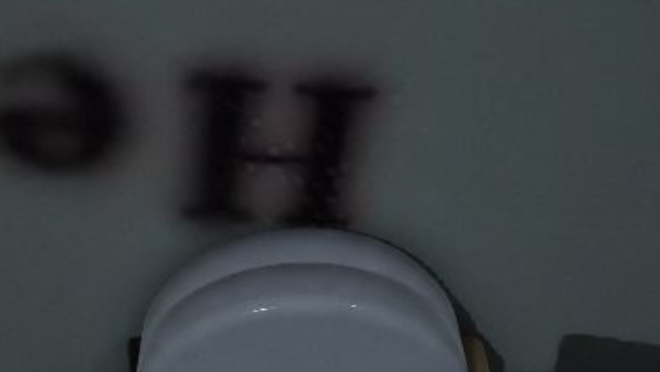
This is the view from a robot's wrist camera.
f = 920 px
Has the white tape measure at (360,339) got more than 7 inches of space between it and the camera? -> No
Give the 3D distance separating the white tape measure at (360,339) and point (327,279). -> 0.4 inches
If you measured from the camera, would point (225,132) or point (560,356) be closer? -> Point (225,132)
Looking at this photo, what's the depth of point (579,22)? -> 4.6 inches
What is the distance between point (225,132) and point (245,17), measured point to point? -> 0.7 inches
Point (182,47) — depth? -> 4.5 inches
